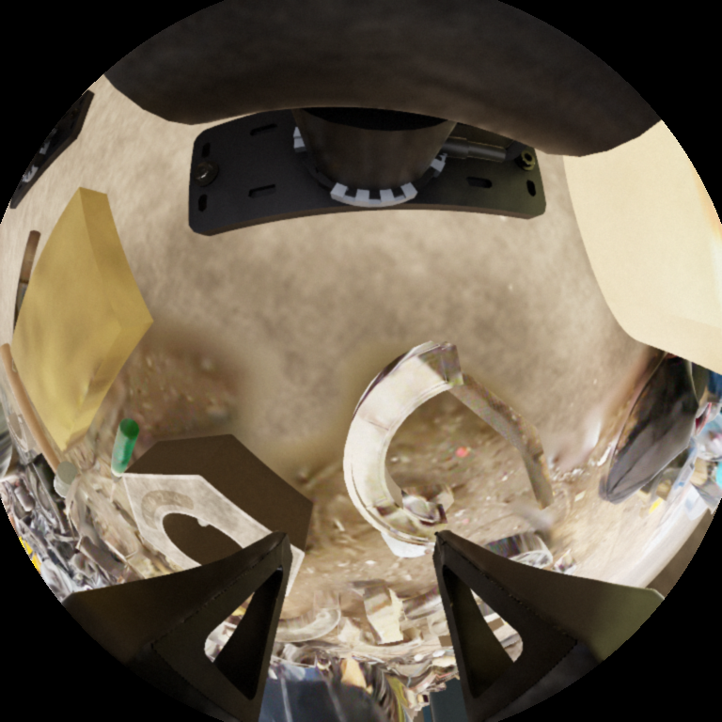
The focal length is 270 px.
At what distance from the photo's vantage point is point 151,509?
0.119 metres

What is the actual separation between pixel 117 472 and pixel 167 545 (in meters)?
0.082

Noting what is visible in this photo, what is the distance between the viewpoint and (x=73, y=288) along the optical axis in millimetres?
95

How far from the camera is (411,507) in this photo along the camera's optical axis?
0.144 meters

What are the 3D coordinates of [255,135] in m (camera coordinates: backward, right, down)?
(-0.097, -0.056, -0.119)

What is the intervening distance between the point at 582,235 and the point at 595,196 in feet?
0.106

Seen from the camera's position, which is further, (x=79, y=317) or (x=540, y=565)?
(x=540, y=565)

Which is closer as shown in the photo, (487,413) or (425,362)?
(425,362)

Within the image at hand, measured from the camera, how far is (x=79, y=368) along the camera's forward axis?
0.109 meters

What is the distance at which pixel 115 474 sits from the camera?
15.0 cm

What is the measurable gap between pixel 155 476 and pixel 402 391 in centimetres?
14.8

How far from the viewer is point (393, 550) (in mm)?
180

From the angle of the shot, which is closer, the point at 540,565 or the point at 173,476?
the point at 173,476

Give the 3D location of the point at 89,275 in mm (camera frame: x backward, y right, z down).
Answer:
(-95, -165, -52)

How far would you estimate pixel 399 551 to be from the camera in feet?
0.594

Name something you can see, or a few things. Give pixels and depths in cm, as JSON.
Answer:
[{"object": "curved half ring", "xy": [367, 444], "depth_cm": 13.1}, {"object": "green handled screwdriver", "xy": [130, 429], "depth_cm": 14.2}, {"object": "bent brown strip", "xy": [541, 478], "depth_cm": 16.4}, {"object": "dark grey bag", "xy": [639, 442], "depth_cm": 14.4}, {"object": "yellow rectangular block", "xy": [97, 306], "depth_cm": 10.0}]

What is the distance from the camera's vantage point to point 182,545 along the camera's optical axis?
0.137 metres

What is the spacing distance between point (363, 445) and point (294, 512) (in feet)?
0.230
